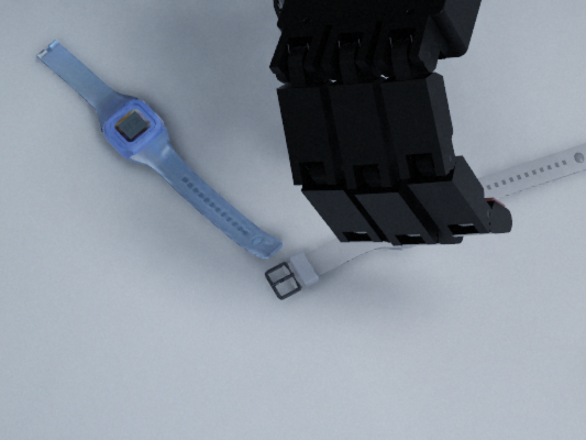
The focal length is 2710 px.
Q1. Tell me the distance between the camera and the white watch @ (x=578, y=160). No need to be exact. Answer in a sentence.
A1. The camera is 1.7 m from the white watch @ (x=578, y=160).

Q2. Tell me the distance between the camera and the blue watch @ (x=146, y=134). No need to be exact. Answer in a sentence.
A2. The camera is 1.7 m from the blue watch @ (x=146, y=134).

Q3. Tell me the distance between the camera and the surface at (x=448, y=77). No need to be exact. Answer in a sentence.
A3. The camera is 1.7 m from the surface at (x=448, y=77).

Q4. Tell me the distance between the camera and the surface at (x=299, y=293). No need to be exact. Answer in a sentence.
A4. The camera is 1.7 m from the surface at (x=299, y=293).

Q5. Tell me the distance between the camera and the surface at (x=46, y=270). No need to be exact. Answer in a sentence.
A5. The camera is 1.7 m from the surface at (x=46, y=270).

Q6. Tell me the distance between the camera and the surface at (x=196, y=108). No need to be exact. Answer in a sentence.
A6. The camera is 1.7 m from the surface at (x=196, y=108).

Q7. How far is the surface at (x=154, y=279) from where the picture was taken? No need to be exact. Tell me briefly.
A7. Close to 1.7 m.

